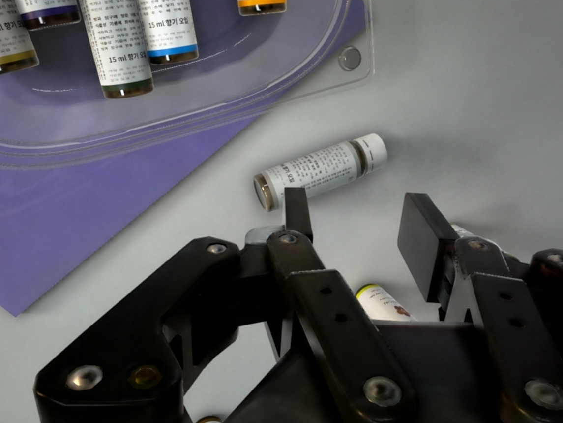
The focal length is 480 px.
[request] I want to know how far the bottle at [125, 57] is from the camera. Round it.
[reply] The bottle at [125, 57] is at a depth of 21 cm.
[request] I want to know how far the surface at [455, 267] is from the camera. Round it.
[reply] The surface at [455, 267] is at a depth of 12 cm.
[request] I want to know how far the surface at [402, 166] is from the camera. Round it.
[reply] The surface at [402, 166] is at a depth of 32 cm.
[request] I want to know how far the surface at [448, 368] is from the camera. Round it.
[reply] The surface at [448, 368] is at a depth of 9 cm.
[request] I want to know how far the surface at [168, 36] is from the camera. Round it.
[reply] The surface at [168, 36] is at a depth of 22 cm.
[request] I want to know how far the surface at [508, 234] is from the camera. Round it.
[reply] The surface at [508, 234] is at a depth of 37 cm.
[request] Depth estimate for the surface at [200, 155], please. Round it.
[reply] The range from the camera to the surface at [200, 155] is 26 cm.
